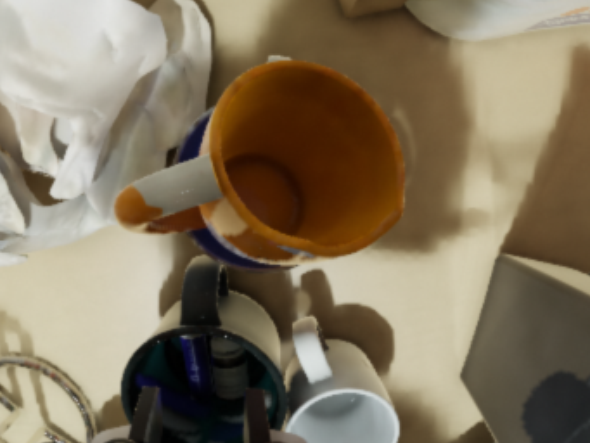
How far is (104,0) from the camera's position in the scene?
0.214 metres

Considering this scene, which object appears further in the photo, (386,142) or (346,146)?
(346,146)

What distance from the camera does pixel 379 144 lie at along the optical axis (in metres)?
0.206

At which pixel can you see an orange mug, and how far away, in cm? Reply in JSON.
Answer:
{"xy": [270, 196], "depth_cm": 26.2}

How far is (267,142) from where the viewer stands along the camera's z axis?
0.251 m

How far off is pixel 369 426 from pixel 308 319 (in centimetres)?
10.4

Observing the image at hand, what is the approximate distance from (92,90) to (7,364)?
0.881 feet

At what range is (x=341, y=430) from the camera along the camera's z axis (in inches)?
13.10

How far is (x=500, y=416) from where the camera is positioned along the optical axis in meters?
0.275

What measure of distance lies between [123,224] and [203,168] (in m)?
0.040

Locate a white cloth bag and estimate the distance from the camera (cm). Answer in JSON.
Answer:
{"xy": [109, 113], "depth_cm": 23.9}

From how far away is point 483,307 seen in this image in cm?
34.6

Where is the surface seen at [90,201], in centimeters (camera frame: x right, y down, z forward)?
(-12.8, -1.4, 26.9)

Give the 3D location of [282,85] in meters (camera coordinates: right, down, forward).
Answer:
(-0.004, -0.061, 0.201)

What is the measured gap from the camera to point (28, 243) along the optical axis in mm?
266

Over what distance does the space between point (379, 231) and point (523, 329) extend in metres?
0.168

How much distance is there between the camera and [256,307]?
1.075ft

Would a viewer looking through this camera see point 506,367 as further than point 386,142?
Yes

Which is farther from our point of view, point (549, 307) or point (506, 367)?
point (506, 367)
